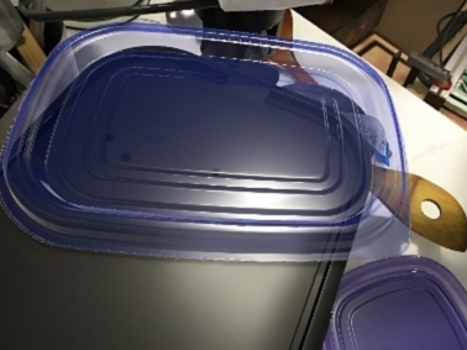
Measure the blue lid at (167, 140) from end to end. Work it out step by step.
Actual size ≈ 15.3 cm
Edges: (10, 129), (407, 159)
Apparent size = √((407 − 10)² + (159 − 129)²) = 398 px
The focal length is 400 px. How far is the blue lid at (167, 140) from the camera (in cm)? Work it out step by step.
Distance = focal length × actual size ÷ apparent size = 400 × 15.3 ÷ 398 = 15.4 cm
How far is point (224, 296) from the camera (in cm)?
13.6
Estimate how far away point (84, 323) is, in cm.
12.5
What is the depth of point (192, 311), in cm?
13.2
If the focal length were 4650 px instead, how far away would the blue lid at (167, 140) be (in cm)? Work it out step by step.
Distance = focal length × actual size ÷ apparent size = 4650 × 15.3 ÷ 398 = 178.8 cm
